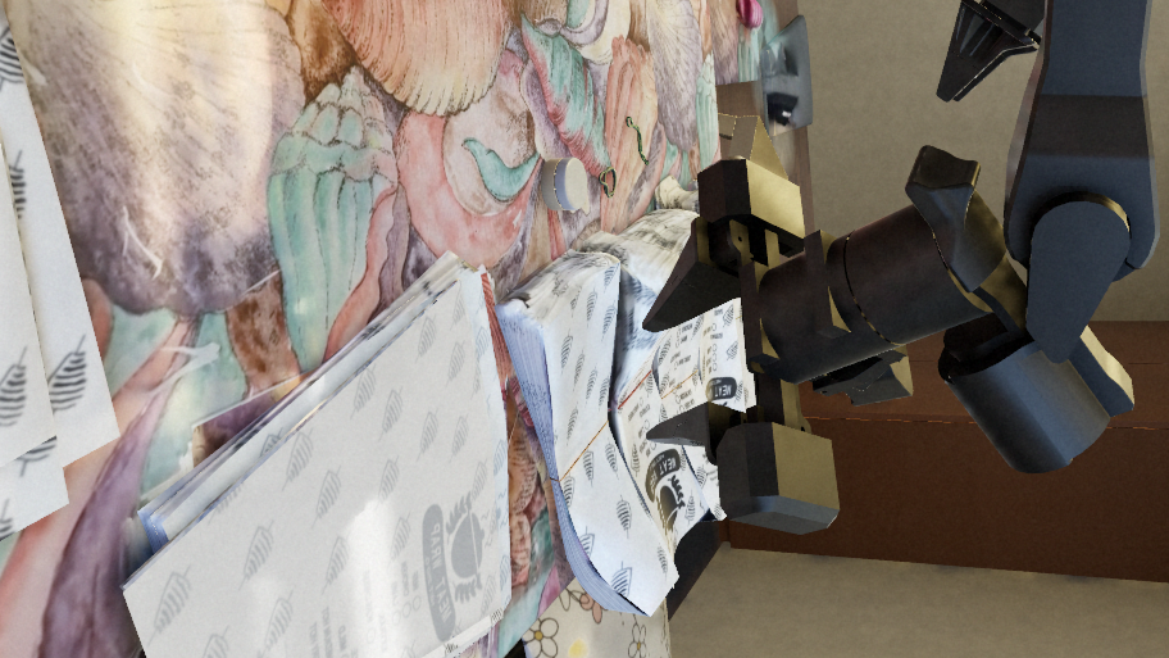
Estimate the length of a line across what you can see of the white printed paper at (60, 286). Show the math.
Real size ≈ 14.9 cm
Endpoints: (17, 53), (91, 451)
Size in the image = √((91 - 17)² + (451 - 53)²) = 405 px
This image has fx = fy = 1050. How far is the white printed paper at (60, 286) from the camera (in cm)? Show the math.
Distance = focal length × real size / size in the image = 1050 × 14.9 / 405 = 38.6 cm
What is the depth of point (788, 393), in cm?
50.7
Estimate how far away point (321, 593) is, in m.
0.510
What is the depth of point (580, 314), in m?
0.748
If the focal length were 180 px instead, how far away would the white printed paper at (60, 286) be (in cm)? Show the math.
Distance = focal length × real size / size in the image = 180 × 14.9 / 405 = 6.6 cm
